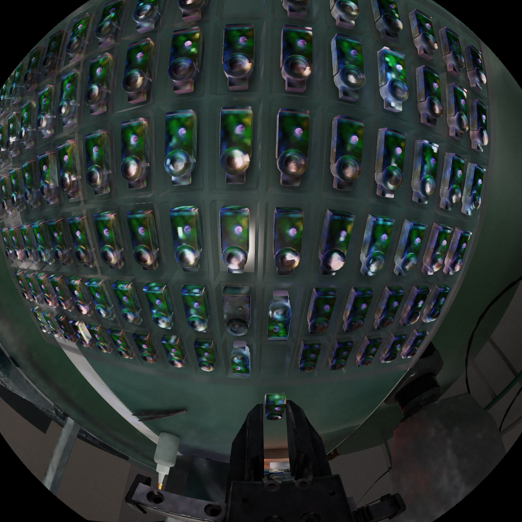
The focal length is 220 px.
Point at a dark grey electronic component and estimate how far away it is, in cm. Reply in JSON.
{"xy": [239, 297], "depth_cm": 10.8}
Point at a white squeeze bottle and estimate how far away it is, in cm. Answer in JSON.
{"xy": [165, 446], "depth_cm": 23.0}
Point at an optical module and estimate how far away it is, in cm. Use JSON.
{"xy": [271, 408], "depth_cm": 11.3}
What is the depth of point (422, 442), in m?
0.16
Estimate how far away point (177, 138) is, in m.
0.07
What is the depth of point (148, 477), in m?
0.04
